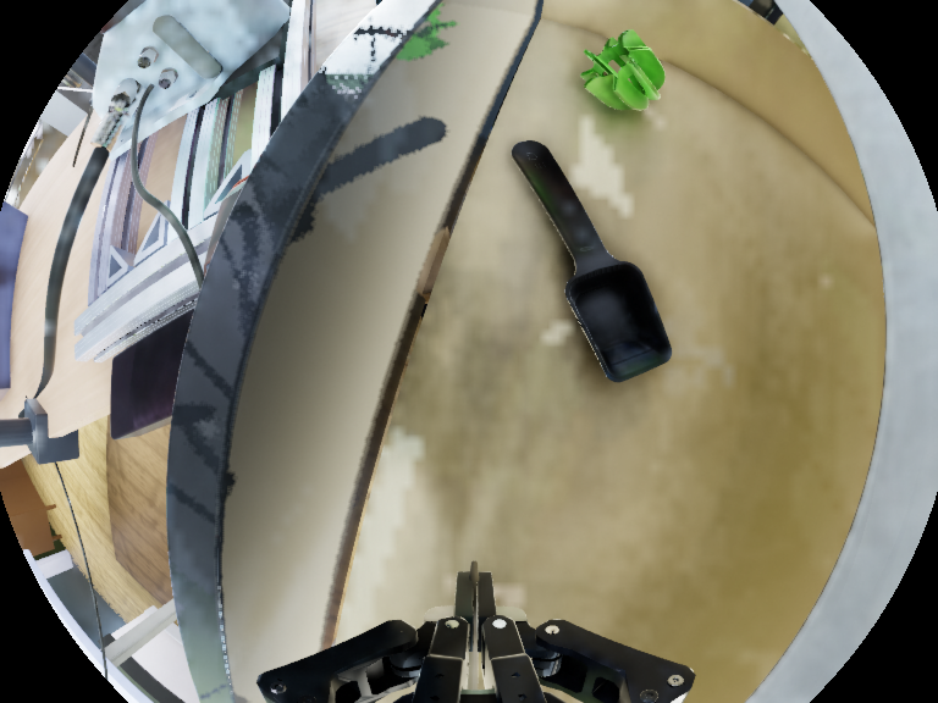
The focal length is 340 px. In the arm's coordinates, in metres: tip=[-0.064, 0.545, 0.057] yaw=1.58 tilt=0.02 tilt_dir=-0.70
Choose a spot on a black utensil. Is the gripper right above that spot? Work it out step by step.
Black utensil: at (622, 294)
Where the gripper would land: (473, 553)
Gap right in the picture ≈ 0.083 m
Gap up in the picture ≈ 0.147 m
Picture right, in the arm's axes = (cos(yaw), sin(yaw)) = (cos(1.58), sin(1.58)) = (-0.009, 1.000)
Picture up, in the arm's axes = (-sin(yaw), cos(yaw)) = (-1.000, -0.009)
Move = gap right × picture right + gap up × picture up = 0.083 × (-0.009, 1.000) + 0.147 × (-1.000, -0.009) = (-0.148, 0.082) m
Goal = tip + move = (-0.064, 0.545) + (-0.148, 0.082) = (-0.212, 0.627) m
Length of the move = √((-0.148)² + 0.082²) = 0.169 m
Lined up (within 0.02 m)? 0.169 ≥ 0.02, so no
